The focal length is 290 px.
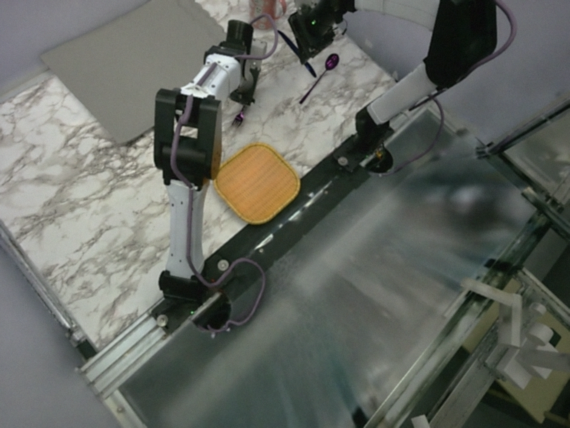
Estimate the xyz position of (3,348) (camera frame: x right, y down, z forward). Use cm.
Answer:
(-51.8, 24.8, 52.8)

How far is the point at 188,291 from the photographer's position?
0.554 meters

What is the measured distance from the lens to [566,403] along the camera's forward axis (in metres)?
1.026

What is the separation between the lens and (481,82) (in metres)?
0.791

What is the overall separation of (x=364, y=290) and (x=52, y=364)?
2.310 feet

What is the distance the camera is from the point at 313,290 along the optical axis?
0.725 m

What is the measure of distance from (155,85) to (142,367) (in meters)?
0.747

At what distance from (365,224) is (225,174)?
1.323 feet

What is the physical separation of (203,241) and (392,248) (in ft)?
1.635

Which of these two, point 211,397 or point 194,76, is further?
point 194,76

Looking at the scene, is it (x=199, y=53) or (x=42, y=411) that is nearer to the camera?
(x=42, y=411)

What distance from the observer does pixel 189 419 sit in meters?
0.630

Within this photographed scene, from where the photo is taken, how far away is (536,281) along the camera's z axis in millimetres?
762

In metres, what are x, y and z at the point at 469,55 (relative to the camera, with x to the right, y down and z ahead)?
(0.282, -0.242, 0.439)

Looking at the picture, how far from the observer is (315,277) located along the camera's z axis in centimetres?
73.5

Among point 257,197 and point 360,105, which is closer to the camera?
point 257,197

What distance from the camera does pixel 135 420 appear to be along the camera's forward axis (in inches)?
24.42
